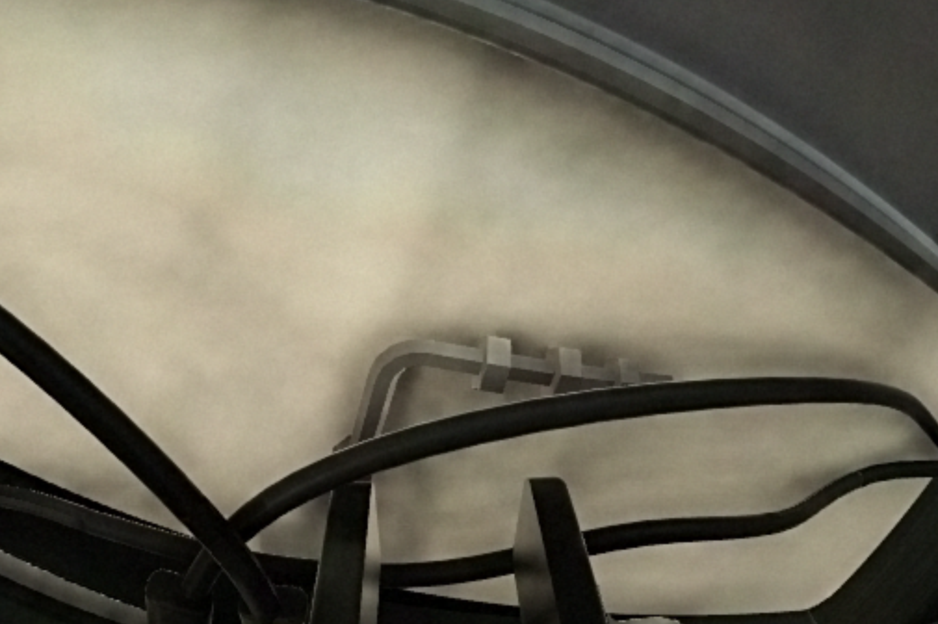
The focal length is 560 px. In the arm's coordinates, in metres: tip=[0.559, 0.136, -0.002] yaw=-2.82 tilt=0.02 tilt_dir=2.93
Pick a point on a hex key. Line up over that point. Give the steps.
Hex key: pixel (487, 374)
Spot straight below the gripper: (443, 453)
Error right in the picture ≈ 0.006 m
Error up in the picture ≈ 0.024 m
Picture right, in the arm's axes = (cos(yaw), sin(yaw)) = (cos(-2.82), sin(-2.82)) = (-0.949, -0.316)
Picture up, in the arm's axes = (-sin(yaw), cos(yaw)) = (0.316, -0.949)
Move = error right * picture right + error up * picture up = 0.006 * (-0.949, -0.316) + 0.024 * (0.316, -0.949) = (0.002, -0.025) m
Target = tip + move = (0.559, 0.136) + (0.002, -0.025) = (0.561, 0.111) m
Length of the move = sqrt(0.002^2 + (-0.025)^2) = 0.025 m
Lined up before the move (within 0.02 m)? 0.025 >= 0.02, so no
